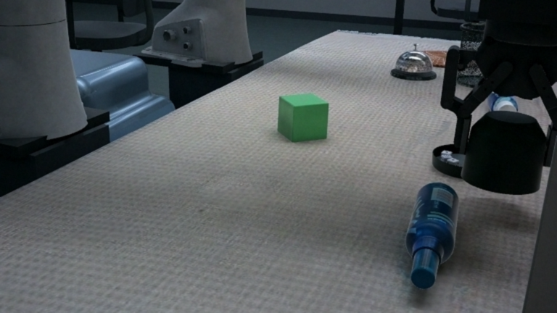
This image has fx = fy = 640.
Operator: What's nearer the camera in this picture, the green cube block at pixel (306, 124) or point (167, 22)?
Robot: green cube block at pixel (306, 124)
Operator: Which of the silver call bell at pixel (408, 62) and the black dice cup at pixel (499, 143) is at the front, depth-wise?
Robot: black dice cup
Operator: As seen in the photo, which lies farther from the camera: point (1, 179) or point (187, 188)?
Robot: point (1, 179)
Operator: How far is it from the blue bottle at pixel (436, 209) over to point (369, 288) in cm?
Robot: 9.9
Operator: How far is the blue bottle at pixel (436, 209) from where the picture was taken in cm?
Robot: 55.8
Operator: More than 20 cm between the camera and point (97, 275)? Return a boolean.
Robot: true
